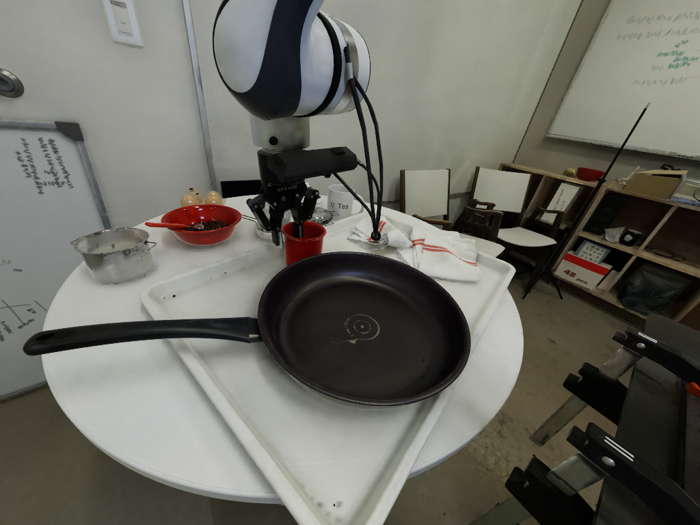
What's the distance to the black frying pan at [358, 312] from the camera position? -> 447 mm.
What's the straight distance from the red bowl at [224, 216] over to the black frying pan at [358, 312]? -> 453 mm.
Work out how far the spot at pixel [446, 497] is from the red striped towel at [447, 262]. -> 814 mm.
